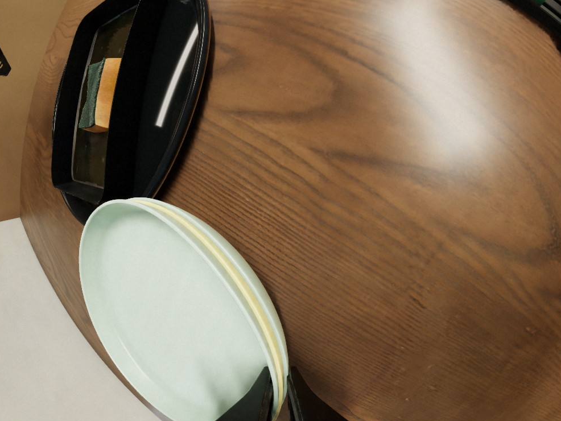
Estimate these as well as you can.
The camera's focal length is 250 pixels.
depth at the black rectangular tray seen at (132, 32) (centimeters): 17.7
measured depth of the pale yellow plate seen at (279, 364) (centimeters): 10.1
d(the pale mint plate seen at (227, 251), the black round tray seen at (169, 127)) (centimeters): 16.4
